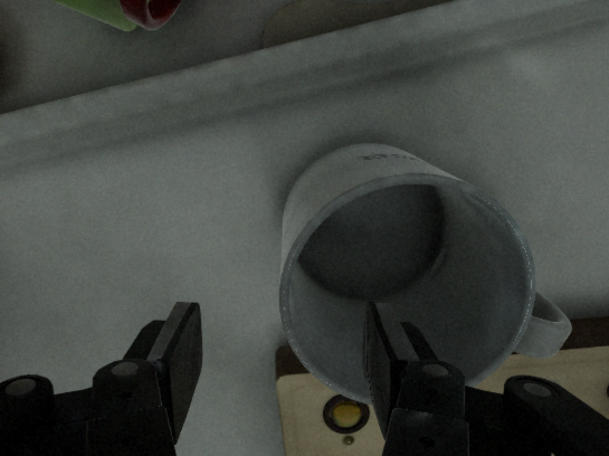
closer: the red mug at pixel column 144, row 12 or the point at column 340, row 12 = red mug at pixel column 144, row 12
depth reading for the point at column 414, row 139 (cm) = 24.5
estimated 3D distance, the point at column 307, row 25 to the red mug at pixel column 144, row 12 (cm) = 8.1
distance from the point at column 321, row 140 to the point at column 582, row 98 (cm) = 12.5
Euclidean distance the point at column 304, row 133 to the point at column 525, row 114 (cm) = 10.6
the point at column 304, row 133 observed depth (cm) = 24.3
